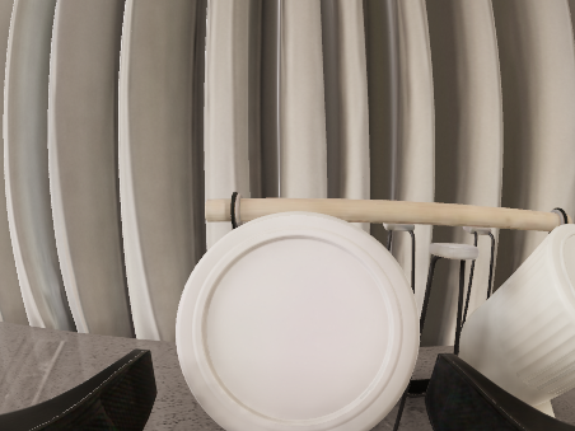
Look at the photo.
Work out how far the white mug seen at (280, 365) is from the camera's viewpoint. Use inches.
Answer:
4.1 inches
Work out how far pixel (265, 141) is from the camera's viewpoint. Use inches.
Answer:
17.0 inches
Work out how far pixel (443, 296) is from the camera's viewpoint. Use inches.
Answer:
15.4 inches
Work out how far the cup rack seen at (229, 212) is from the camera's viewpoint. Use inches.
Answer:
7.5 inches
